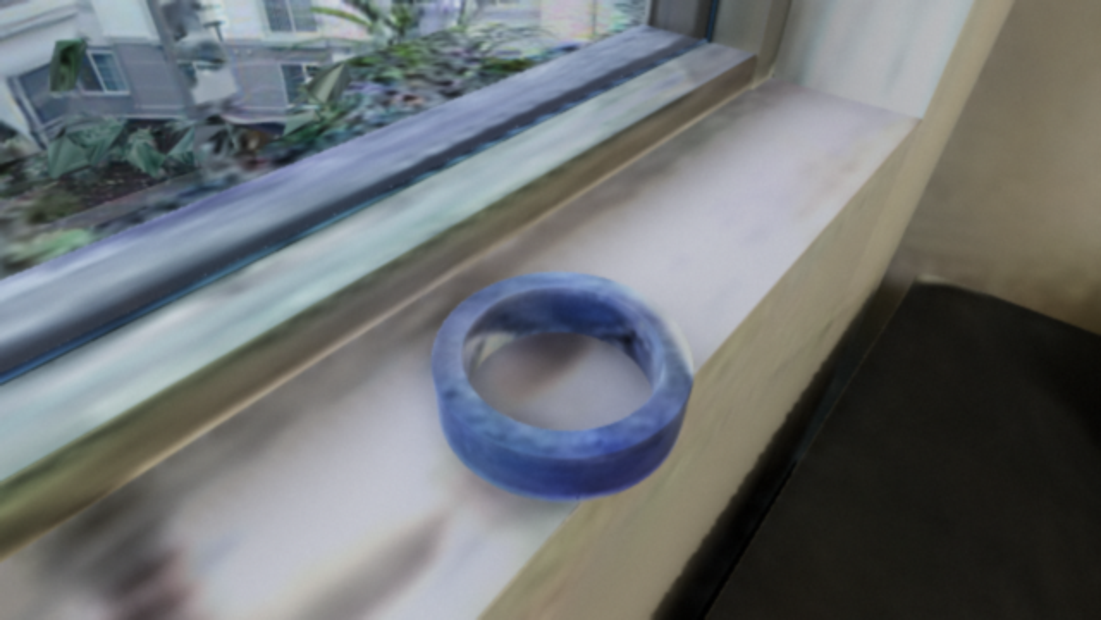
Does the blue ring at (503,438) stretch wider than 0.049 meters? (yes/no)
Yes
